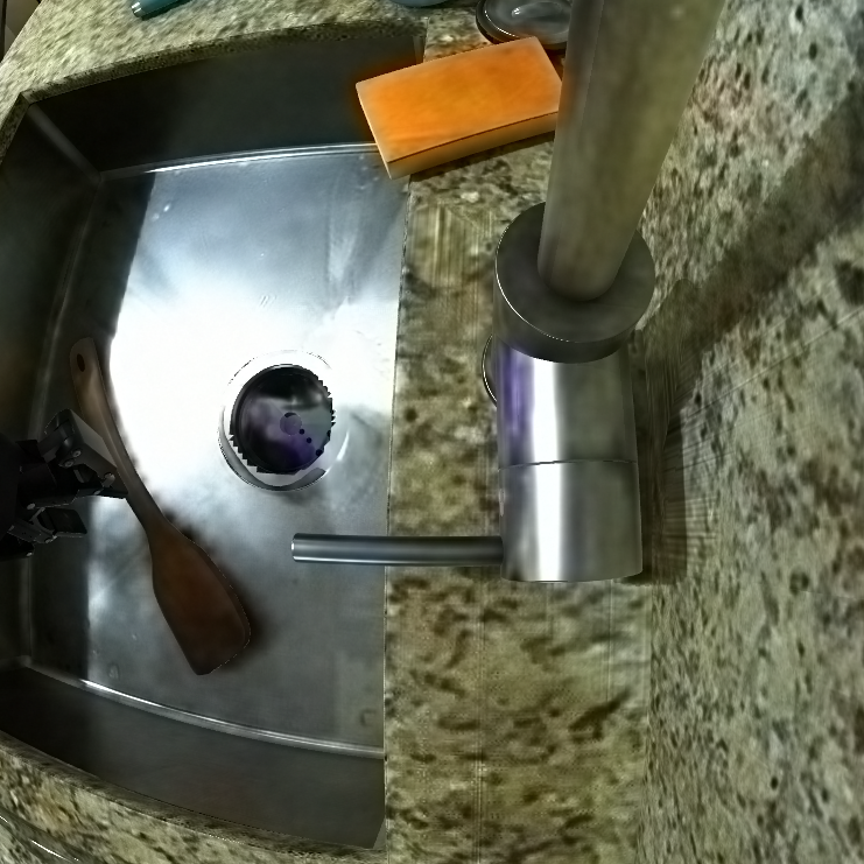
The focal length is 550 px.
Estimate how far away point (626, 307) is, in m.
0.156
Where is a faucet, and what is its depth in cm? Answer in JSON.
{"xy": [545, 349], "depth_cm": 16.4}
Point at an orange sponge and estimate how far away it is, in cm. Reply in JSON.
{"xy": [498, 79], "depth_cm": 29.1}
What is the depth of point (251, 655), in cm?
36.0
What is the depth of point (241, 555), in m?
0.385
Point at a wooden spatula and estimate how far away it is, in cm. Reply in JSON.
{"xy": [212, 634], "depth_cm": 34.9}
